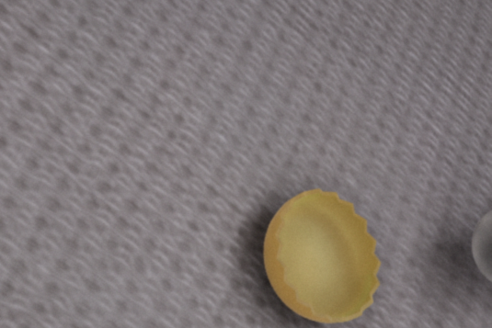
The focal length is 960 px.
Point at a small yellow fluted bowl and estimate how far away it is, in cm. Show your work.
Location: (337, 277)
Edges: (307, 191), (334, 322)
Size in the image = sqrt((334 - 307)^2 + (322 - 191)^2) = 134 px
Physical size: about 4.6 cm
Depth = focal length * physical size / size in the image = 960 * 4.6 / 134 = 33.0 cm
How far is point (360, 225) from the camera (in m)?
0.345
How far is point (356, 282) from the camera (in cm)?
34.6
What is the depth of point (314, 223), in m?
0.348
